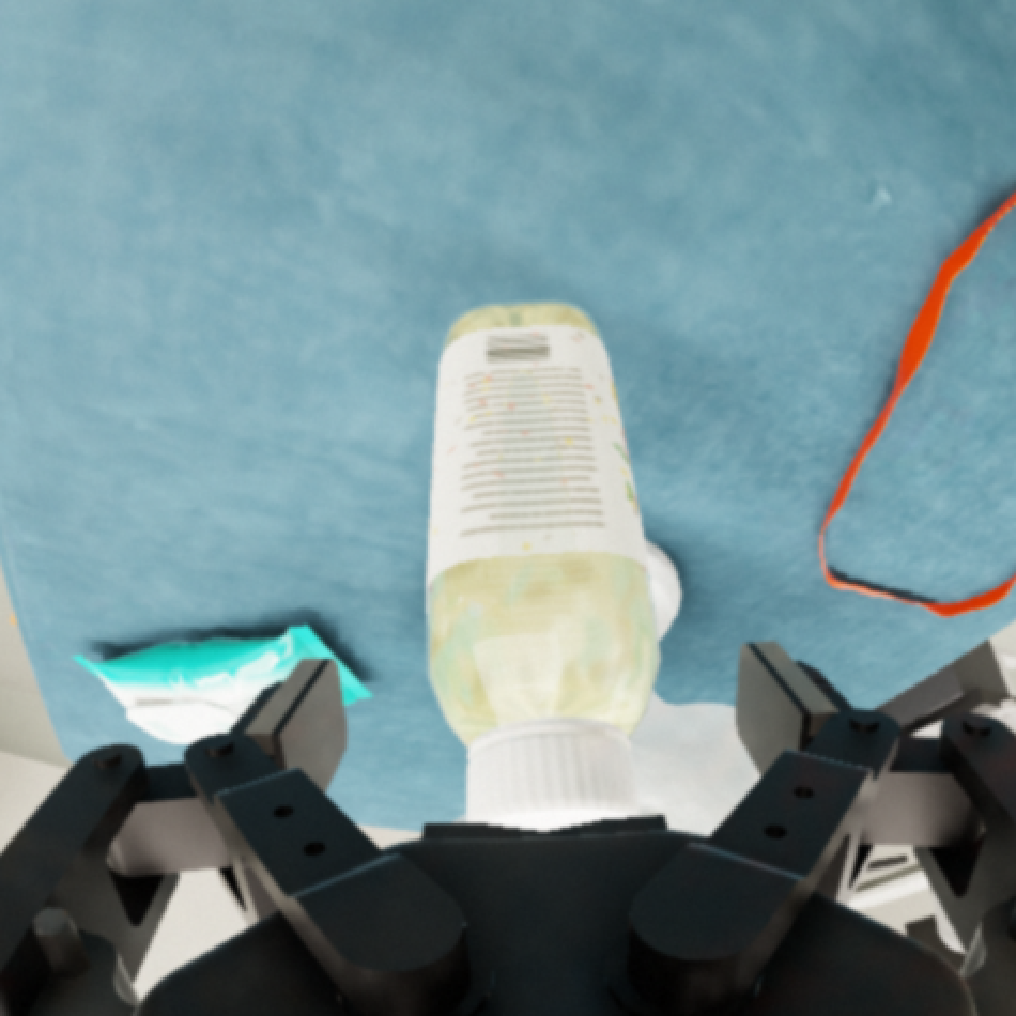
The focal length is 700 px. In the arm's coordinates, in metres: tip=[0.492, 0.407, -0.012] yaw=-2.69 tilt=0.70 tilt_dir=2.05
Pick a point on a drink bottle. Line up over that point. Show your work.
Drink bottle: pixel (495, 604)
Spot straight below the gripper: (538, 650)
Gap right in the picture ≈ -0.009 m
Gap up in the picture ≈ 0.001 m
Picture right, in the arm's axes = (cos(yaw), sin(yaw)) = (cos(-2.69), sin(-2.69)) = (-0.900, -0.436)
Picture up, in the arm's axes = (-sin(yaw), cos(yaw)) = (0.436, -0.900)
Move = gap right × picture right + gap up × picture up = -0.009 × (-0.900, -0.436) + 0.001 × (0.436, -0.900) = (0.009, 0.003) m
Target = tip + move = (0.492, 0.407) + (0.009, 0.003) = (0.501, 0.410) m
Length of the move = √(0.009² + 0.003²) = 0.009 m
Lined up before moving (within 0.02 m)? 0.009 < 0.02, so yes
